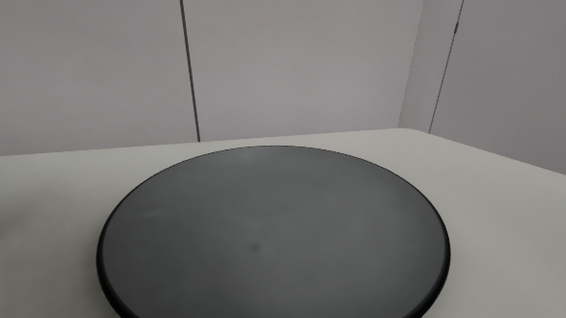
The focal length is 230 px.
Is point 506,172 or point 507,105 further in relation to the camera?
point 507,105

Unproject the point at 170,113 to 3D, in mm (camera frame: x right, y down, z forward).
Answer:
(-169, -69, 351)

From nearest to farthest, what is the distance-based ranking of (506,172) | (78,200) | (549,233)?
(549,233) → (78,200) → (506,172)

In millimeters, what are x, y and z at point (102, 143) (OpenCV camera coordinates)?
(-262, -23, 341)

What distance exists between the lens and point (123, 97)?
1.072 ft

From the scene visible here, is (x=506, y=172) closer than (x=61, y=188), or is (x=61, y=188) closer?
(x=61, y=188)

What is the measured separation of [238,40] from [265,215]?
0.917 ft

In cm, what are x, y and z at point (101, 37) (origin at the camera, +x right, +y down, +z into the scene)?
(-23.2, -15.4, 29.7)

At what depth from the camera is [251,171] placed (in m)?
0.244

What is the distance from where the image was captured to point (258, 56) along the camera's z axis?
1.178 feet

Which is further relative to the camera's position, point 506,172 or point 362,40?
point 362,40

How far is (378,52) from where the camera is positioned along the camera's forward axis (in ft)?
1.367

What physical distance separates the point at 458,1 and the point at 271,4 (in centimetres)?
52.3

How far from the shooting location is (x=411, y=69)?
17.89 inches

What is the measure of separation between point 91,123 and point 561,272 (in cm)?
49.3

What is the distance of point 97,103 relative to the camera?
321 millimetres

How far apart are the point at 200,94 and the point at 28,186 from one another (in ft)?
0.703

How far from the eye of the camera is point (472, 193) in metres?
0.224

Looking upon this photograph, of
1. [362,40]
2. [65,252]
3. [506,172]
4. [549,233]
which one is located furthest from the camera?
[362,40]

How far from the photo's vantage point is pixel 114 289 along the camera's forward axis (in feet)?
0.330

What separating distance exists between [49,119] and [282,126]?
326 mm

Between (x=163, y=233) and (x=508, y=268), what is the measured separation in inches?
8.54

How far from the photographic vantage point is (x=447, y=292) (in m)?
0.123
